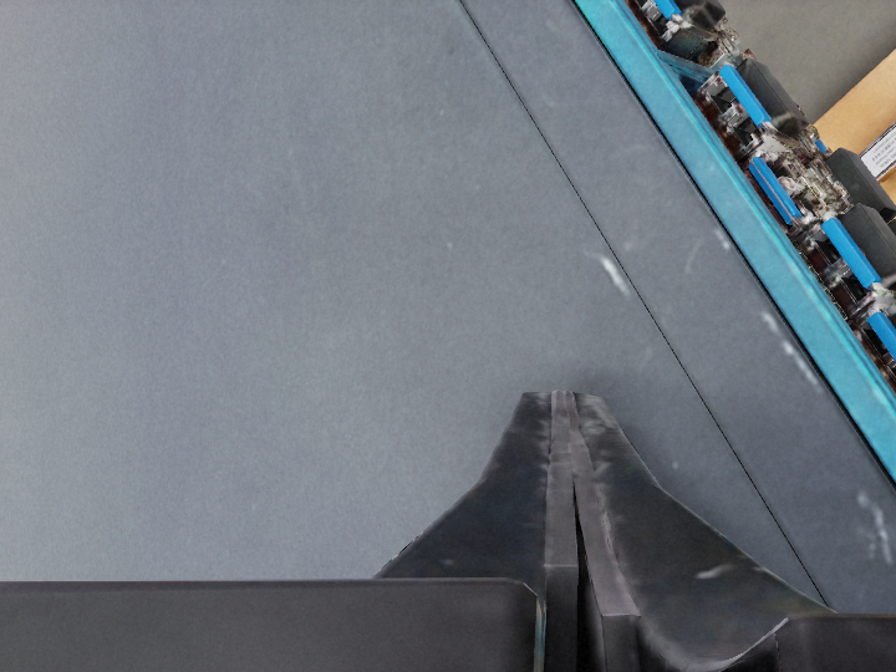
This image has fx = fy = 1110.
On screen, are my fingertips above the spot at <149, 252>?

no

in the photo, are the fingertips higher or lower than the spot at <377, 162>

lower

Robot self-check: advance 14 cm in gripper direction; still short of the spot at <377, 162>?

no

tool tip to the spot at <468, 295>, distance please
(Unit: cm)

4.1

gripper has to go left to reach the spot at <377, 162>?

yes

